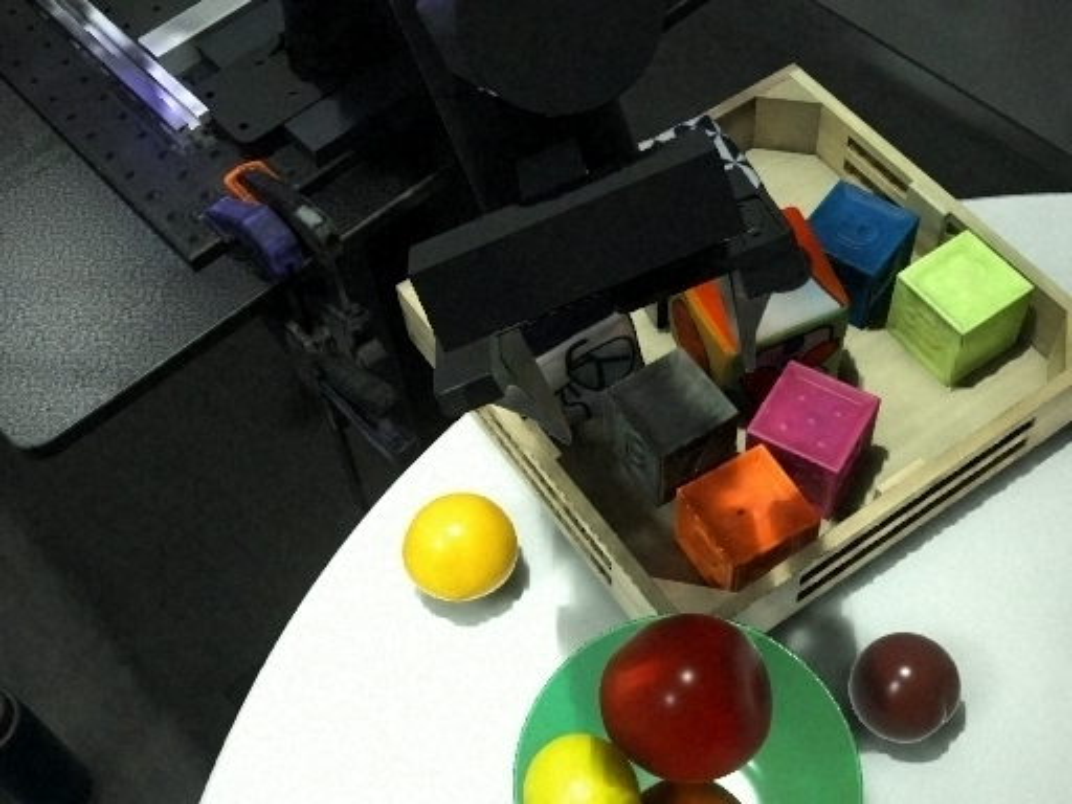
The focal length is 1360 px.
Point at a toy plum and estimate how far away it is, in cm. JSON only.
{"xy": [907, 666], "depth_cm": 64.5}
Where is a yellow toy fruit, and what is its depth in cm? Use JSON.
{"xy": [440, 560], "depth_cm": 69.9}
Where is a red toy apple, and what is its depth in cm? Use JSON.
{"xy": [691, 710], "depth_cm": 57.9}
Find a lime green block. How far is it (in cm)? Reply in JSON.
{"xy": [968, 319], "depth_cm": 74.8}
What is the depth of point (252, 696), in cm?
71.9
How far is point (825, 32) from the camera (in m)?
2.010
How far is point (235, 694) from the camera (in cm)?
138.7
